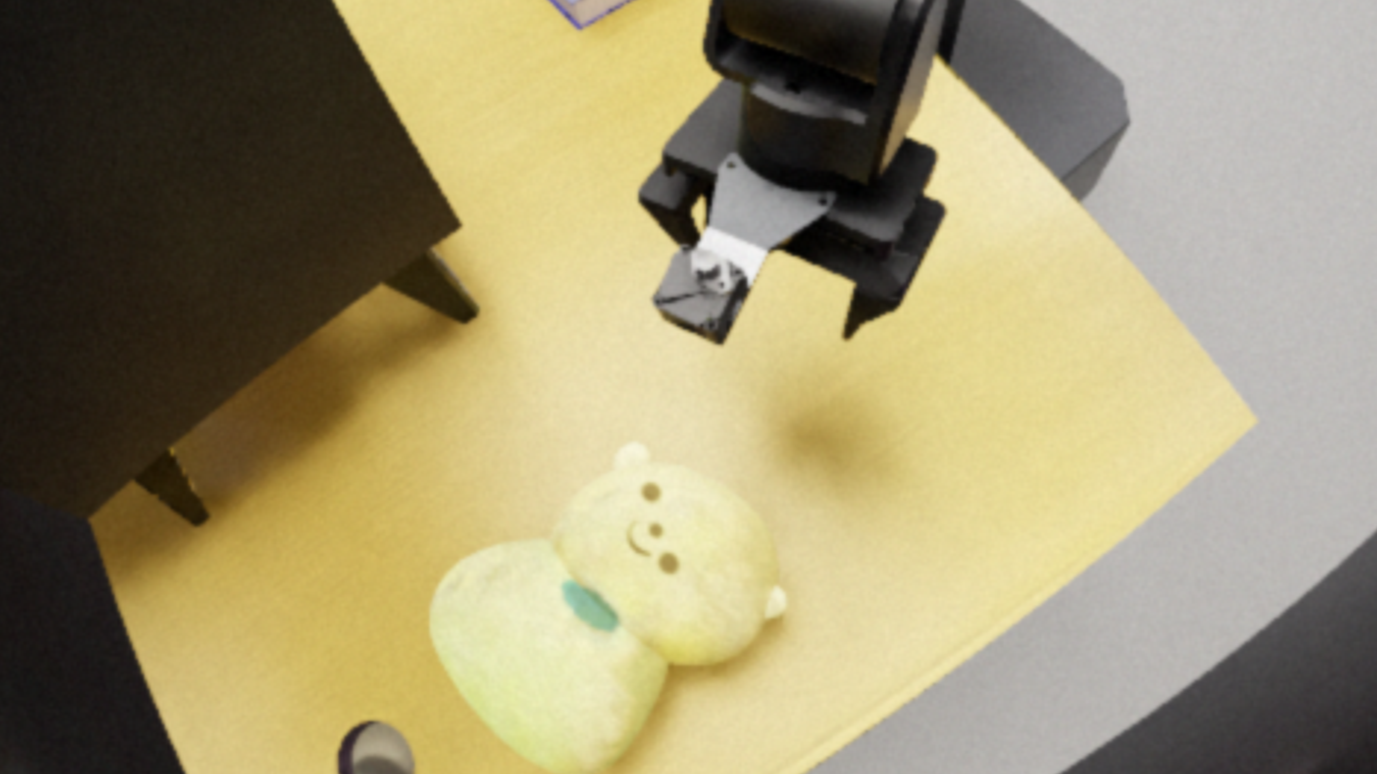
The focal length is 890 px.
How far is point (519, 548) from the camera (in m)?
0.49
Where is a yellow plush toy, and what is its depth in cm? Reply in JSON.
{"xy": [645, 563], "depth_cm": 47.2}
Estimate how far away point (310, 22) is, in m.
0.32
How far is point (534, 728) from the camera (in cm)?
45.2
